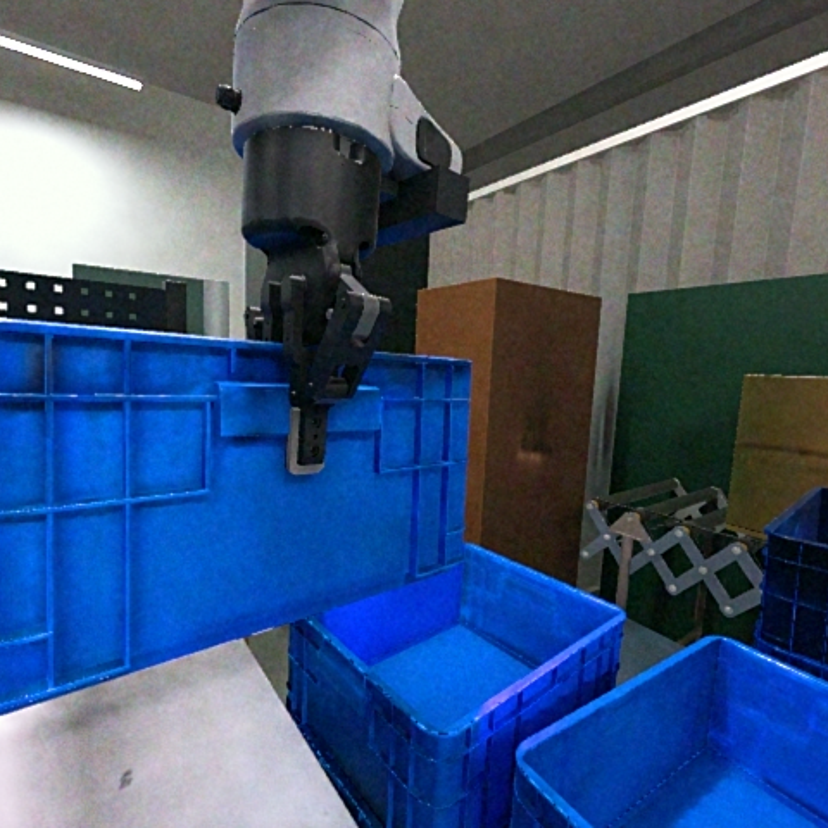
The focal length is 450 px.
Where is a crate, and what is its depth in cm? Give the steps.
Position in the image: (175, 547)
Opposite edges: (189, 655), (203, 336)
Apparent size = √((203 - 189)² + (655 - 336)²) = 319 px
Physical size ≈ 17.1 cm
Distance = focal length · physical size / apparent size = 450 · 17.1 / 319 = 24.1 cm
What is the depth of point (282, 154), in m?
0.214
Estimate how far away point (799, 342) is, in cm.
135.6
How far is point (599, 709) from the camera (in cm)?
47.0
